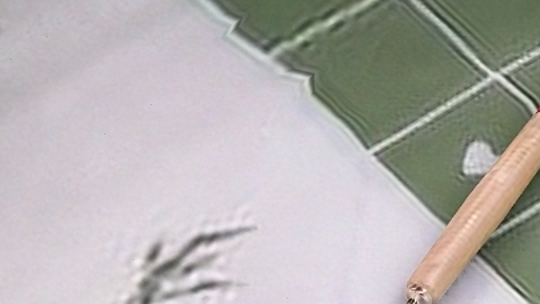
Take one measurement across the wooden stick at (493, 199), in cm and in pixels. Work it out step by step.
True span ≈ 1.2 cm
Edges: (476, 187), (508, 211)
Span in pixels = sqrt((508 - 476)^2 + (211 - 187)^2) = 40 px
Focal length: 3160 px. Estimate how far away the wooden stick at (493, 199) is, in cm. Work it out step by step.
Distance = focal length * true span / span in pixels = 3160 * 1.2 / 40 = 94.8 cm
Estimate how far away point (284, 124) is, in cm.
95.2
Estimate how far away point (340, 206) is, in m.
0.933
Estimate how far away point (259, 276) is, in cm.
91.4
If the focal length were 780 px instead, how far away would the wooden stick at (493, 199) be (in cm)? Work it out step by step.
Distance = focal length * true span / span in pixels = 780 * 1.2 / 40 = 23.4 cm
